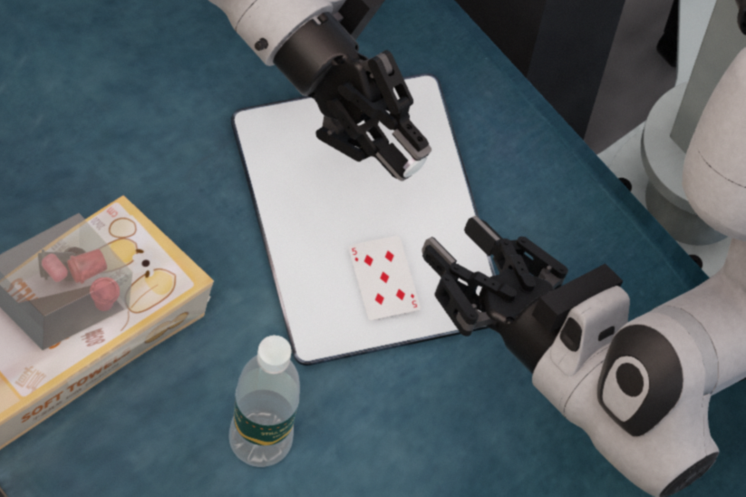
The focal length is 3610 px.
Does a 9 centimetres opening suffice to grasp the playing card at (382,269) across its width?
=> Yes.
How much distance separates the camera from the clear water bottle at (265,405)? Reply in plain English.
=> 343 centimetres.
